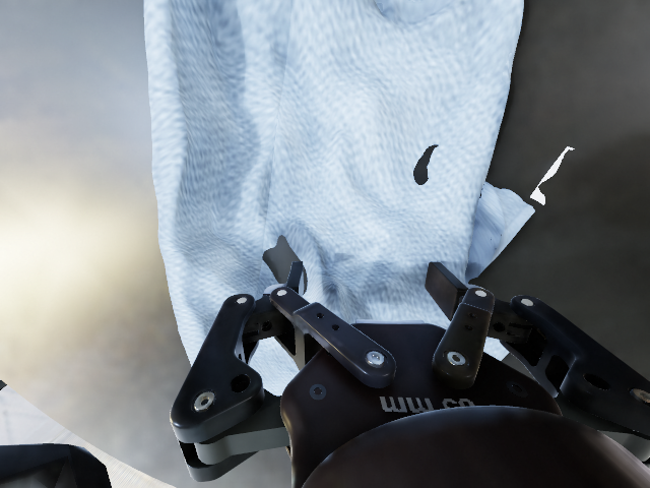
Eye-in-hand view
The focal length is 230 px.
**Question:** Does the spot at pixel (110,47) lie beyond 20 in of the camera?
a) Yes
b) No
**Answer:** b

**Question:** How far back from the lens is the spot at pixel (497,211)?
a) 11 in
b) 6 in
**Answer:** b

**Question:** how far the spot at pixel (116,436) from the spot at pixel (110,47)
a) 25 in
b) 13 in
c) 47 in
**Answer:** a

